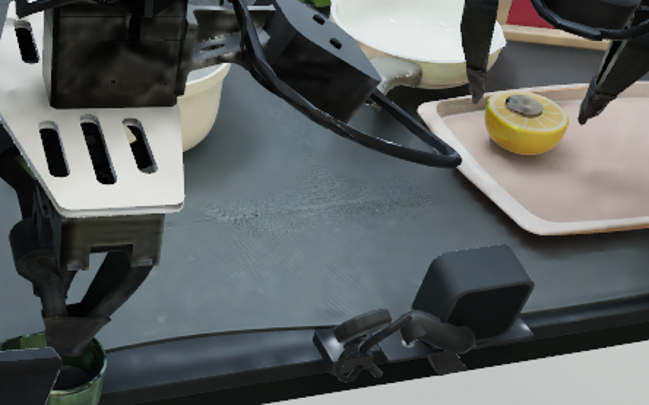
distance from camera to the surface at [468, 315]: 21.4 inches
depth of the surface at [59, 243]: 14.4 inches
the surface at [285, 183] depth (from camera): 26.0 inches
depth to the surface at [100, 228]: 14.3 inches
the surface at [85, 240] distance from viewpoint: 14.4 inches
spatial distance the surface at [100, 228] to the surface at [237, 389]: 7.4 inches
